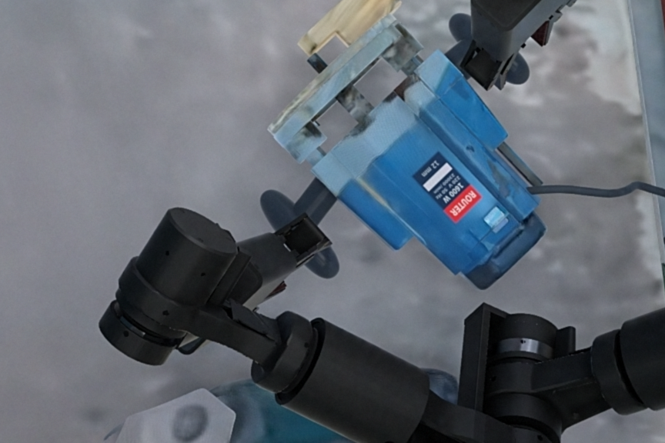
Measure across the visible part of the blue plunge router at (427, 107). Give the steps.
Actual size: about 22.9 cm
Edges: (388, 246), (455, 13)
Size in pixels = sqrt((455 - 388)^2 + (246 - 13)^2) = 242 px
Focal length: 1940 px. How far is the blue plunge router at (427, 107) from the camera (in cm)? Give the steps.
Distance = focal length * actual size / size in pixels = 1940 * 22.9 / 242 = 183.6 cm
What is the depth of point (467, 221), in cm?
178.5
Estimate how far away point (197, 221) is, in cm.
141.3
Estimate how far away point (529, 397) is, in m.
1.52
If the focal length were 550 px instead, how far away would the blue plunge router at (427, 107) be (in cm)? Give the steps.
Distance = focal length * actual size / size in pixels = 550 * 22.9 / 242 = 52.0 cm
